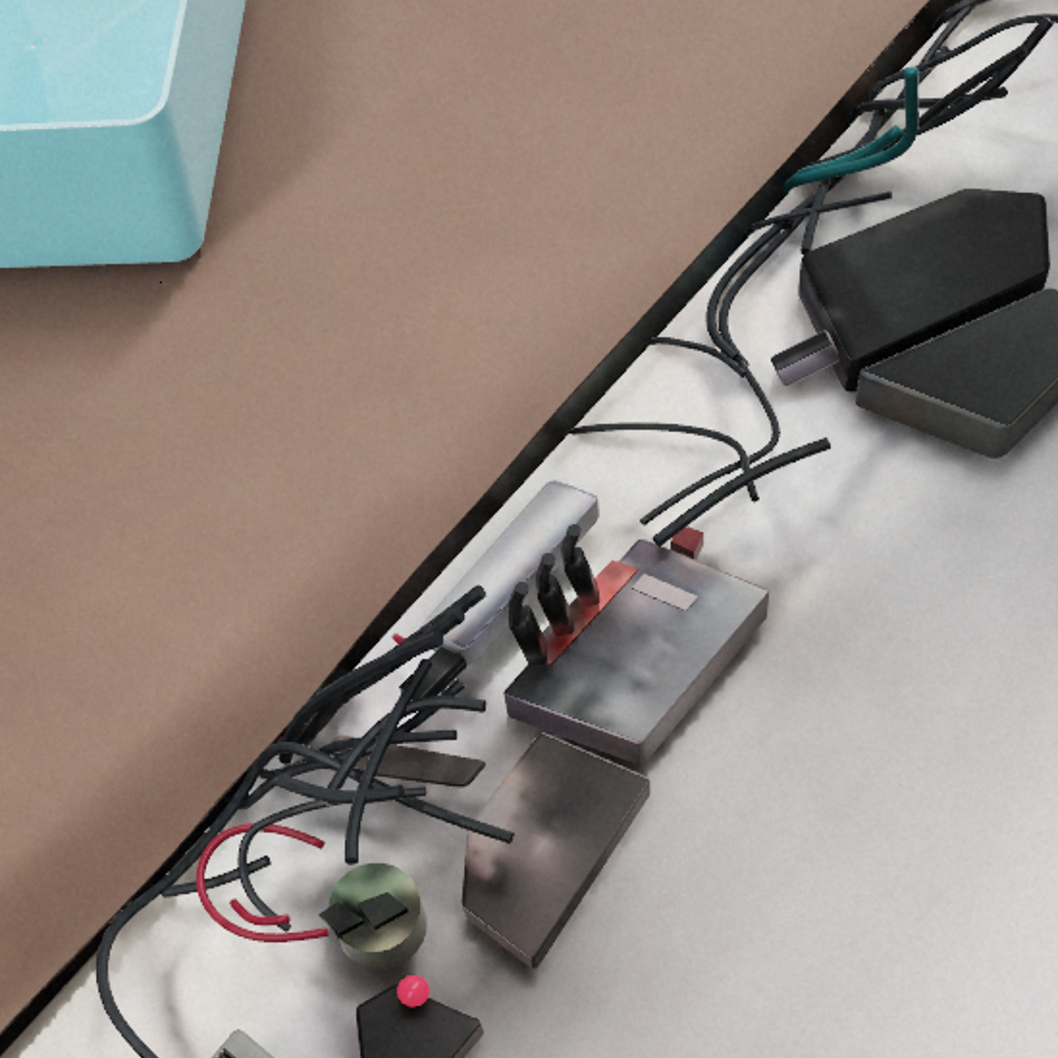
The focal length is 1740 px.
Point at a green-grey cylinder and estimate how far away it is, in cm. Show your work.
Location: (378, 933)
Opposite edges: (347, 873), (410, 958)
Apparent size = √((410 − 347)² + (958 − 873)²) = 106 px
True size ≈ 4.0 cm
Depth = focal length × true size ÷ apparent size = 1740 × 4.0 ÷ 106 = 65.7 cm
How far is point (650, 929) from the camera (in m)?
0.647
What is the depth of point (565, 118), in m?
0.842
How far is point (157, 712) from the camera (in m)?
0.715
